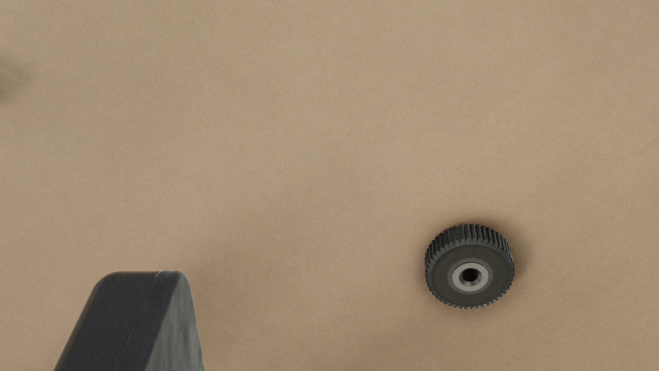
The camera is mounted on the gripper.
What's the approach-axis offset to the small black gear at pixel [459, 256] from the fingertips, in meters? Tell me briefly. Around 0.104 meters to go.
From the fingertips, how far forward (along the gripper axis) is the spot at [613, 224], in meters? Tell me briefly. The spot at [613, 224]: 0.112 meters.
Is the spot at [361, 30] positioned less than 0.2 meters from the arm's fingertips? Yes.
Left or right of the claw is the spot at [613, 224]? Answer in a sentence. For the spot at [613, 224], it's right.
